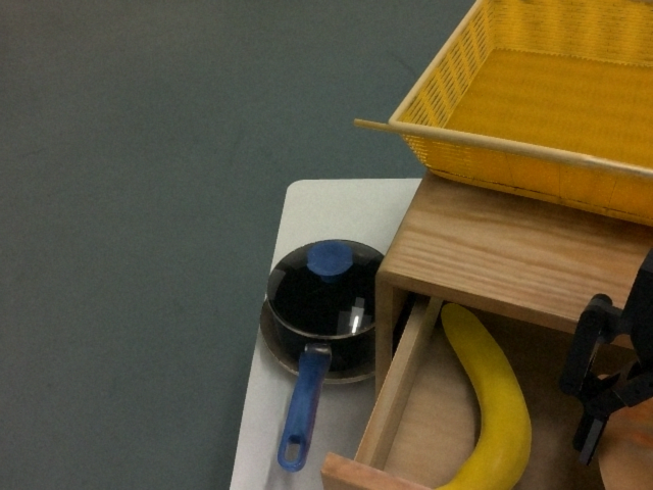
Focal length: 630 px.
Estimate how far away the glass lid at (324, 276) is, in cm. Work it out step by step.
True size ≈ 12.8 cm
Edge pixels: (316, 337), (329, 240)
Size in the image = √((329 - 316)² + (337 - 240)²) = 98 px
Depth = focal length · true size / size in the image = 630 · 12.8 / 98 = 82.3 cm
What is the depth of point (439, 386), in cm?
55.4
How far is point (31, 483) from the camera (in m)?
1.567
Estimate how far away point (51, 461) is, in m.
1.606
